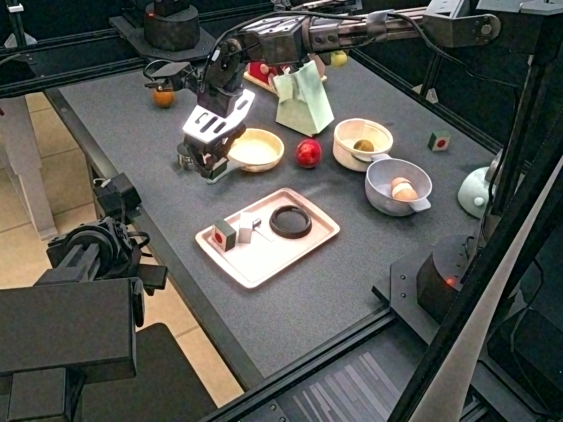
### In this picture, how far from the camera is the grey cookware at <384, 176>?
1.010 m

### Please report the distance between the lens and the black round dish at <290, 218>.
0.909 m

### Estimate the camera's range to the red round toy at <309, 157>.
1.000 m

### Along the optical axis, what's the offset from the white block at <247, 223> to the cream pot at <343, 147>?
0.165 m

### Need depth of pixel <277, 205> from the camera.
0.937 m

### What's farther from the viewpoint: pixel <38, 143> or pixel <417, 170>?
pixel <38, 143>

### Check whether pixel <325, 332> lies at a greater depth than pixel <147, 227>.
no

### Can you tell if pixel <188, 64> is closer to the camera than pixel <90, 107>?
yes

